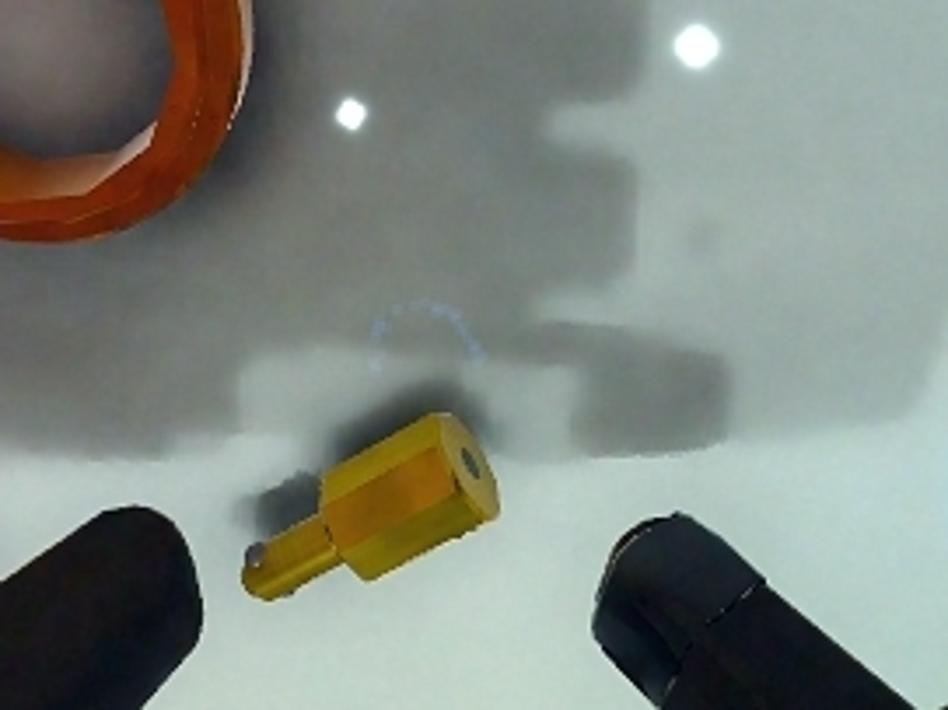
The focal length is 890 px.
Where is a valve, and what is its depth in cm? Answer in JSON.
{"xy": [393, 480], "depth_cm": 10.4}
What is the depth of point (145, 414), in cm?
11.4
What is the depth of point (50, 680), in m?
0.079
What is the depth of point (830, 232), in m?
0.102
